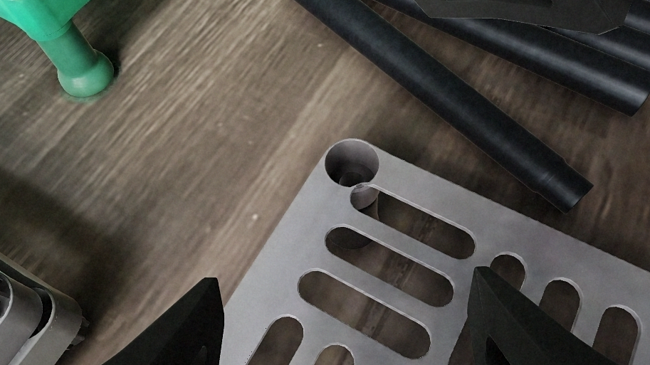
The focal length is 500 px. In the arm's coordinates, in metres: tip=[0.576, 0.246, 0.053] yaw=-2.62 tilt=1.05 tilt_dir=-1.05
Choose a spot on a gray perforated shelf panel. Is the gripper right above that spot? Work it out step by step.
Gray perforated shelf panel: at (649, 302)
Spot straight below the gripper: (346, 340)
Gap right in the picture ≈ 0.102 m
Gap up in the picture ≈ 0.012 m
Picture right, in the arm's axes = (cos(yaw), sin(yaw)) = (cos(-2.62), sin(-2.62)) = (-0.867, -0.498)
Picture up, in the arm's axes = (-sin(yaw), cos(yaw)) = (0.498, -0.867)
Move = gap right × picture right + gap up × picture up = 0.102 × (-0.867, -0.498) + 0.012 × (0.498, -0.867) = (-0.082, -0.061) m
New position = tip + move = (0.576, 0.246) + (-0.082, -0.061) = (0.494, 0.185) m
Distance to move = √((-0.082)² + (-0.061)²) = 0.102 m
Lined up (within 0.02 m)? 0.102 ≥ 0.02, so no
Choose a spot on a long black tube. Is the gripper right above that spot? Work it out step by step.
Long black tube: at (552, 168)
Spot straight below the gripper: (346, 340)
Gap right in the picture ≈ 0.098 m
Gap up in the picture ≈ 0.086 m
Picture right, in the arm's axes = (cos(yaw), sin(yaw)) = (cos(-2.62), sin(-2.62)) = (-0.867, -0.498)
Picture up, in the arm's axes = (-sin(yaw), cos(yaw)) = (0.498, -0.867)
Move = gap right × picture right + gap up × picture up = 0.098 × (-0.867, -0.498) + 0.086 × (0.498, -0.867) = (-0.042, -0.123) m
New position = tip + move = (0.576, 0.246) + (-0.042, -0.123) = (0.534, 0.123) m
Distance to move = √((-0.042)² + (-0.123)²) = 0.130 m
Lined up (within 0.02 m)? 0.130 ≥ 0.02, so no
